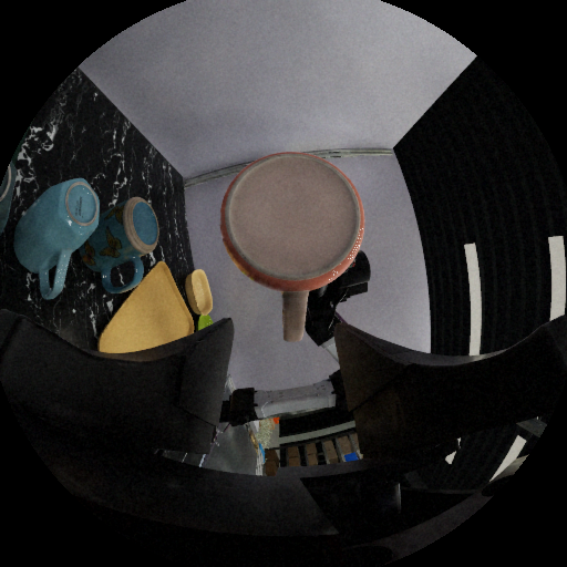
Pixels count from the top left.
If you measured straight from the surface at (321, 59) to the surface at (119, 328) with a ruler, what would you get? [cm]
Between the surface at (321, 59) and the surface at (119, 328), the distance is 71.7 centimeters.
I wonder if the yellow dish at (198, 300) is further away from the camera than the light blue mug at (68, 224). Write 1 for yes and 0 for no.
1
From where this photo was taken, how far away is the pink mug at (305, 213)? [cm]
The camera's distance to the pink mug at (305, 213) comes out to 10.2 centimeters.
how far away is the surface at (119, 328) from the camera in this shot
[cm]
The estimated depth of the surface at (119, 328) from the camera is 26.2 centimeters.
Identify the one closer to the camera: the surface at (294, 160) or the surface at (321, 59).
Of the surface at (294, 160) and the surface at (321, 59), nearest the camera position is the surface at (294, 160).
